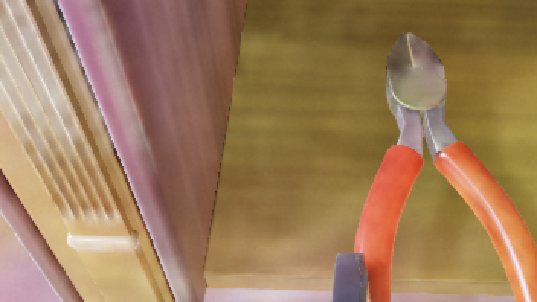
* **jaw tip to pixel (377, 118) distance:** 0.103 meters.
* **fingertip-to-pixel (421, 257) lateral offset:** Left: 0.003 meters.
* **forward distance from the gripper tips along the tool axis to pixel (421, 257):** 0.049 meters.
